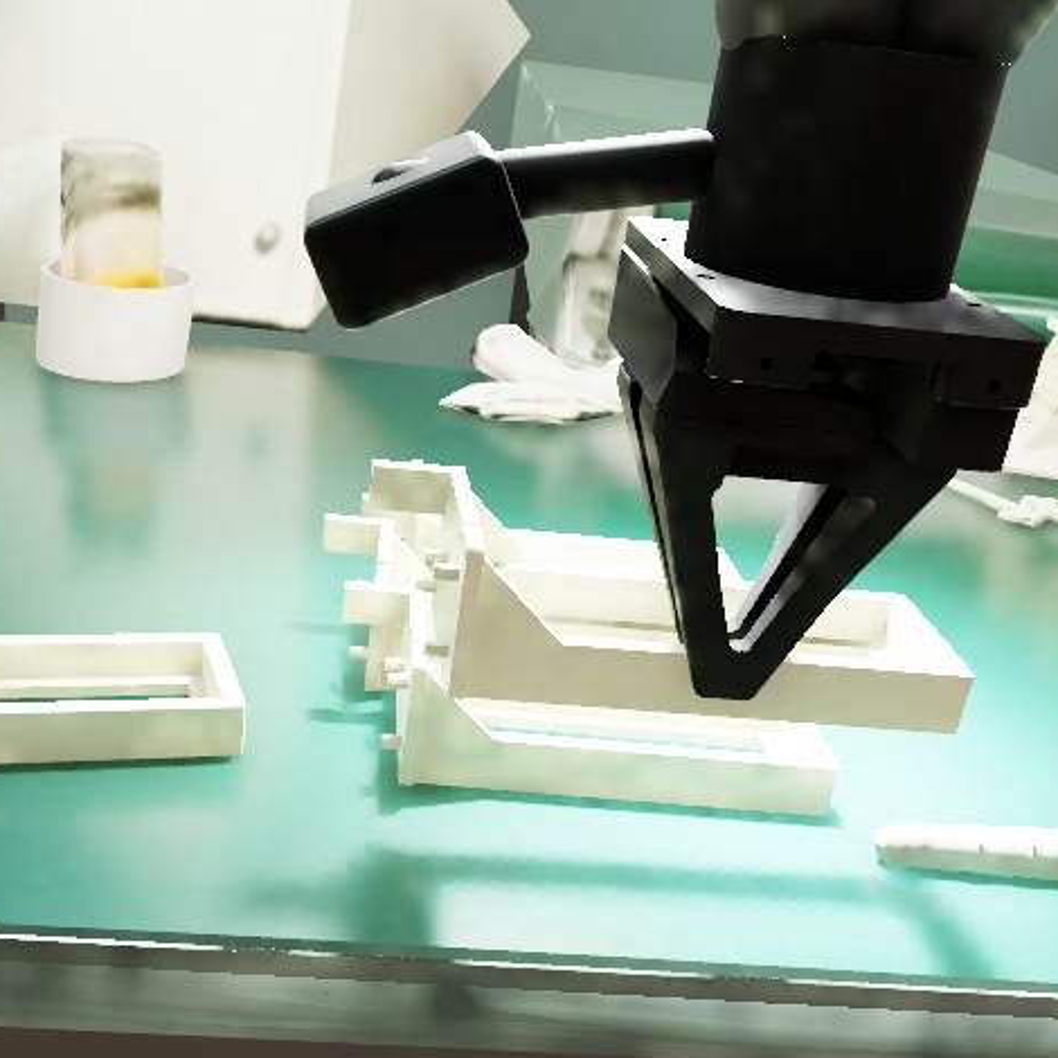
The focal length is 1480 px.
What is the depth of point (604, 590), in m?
0.40
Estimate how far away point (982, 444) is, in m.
0.29
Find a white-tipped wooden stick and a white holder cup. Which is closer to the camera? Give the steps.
White-tipped wooden stick: at (957, 840), depth ≈ 42.3 cm
White holder cup: at (64, 345), depth ≈ 78.3 cm
Depths: 42.3 < 78.3
Closer to the camera: white-tipped wooden stick
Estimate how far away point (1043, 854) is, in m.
0.42
